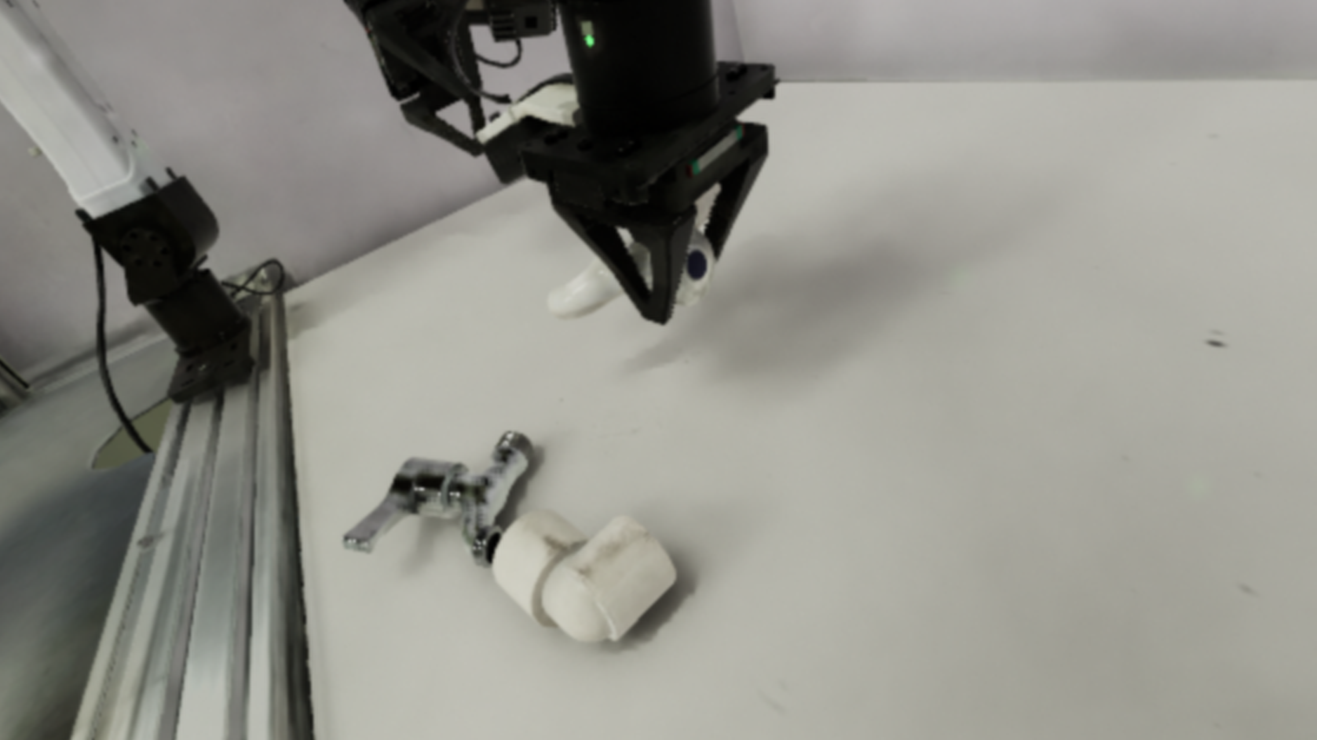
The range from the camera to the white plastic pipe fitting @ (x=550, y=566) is 23cm.
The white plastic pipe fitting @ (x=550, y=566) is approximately 6cm in width.
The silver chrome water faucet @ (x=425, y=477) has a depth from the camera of 31cm.
